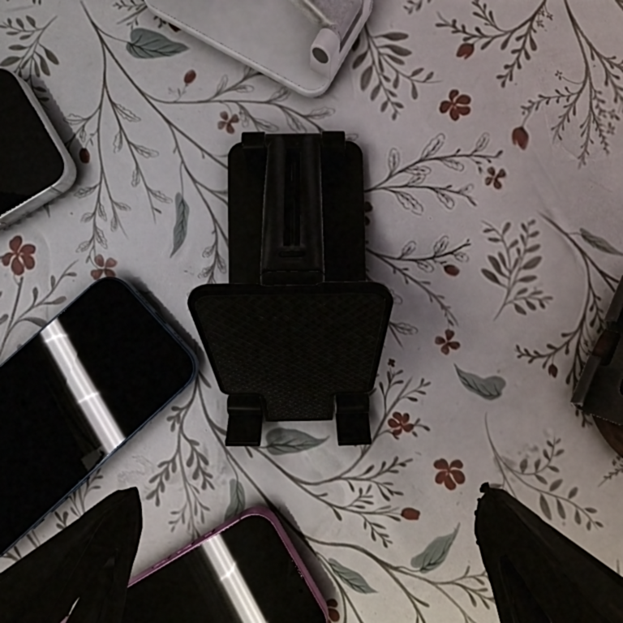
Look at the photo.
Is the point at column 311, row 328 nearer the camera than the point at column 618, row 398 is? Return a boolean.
true

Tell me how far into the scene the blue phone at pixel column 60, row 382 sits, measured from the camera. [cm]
18.6

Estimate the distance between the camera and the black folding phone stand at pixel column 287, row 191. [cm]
16.3

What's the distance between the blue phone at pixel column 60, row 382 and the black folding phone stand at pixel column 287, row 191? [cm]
14.8

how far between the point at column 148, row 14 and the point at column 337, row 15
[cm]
10.9

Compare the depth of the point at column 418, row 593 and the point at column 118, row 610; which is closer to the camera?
point at column 118, row 610

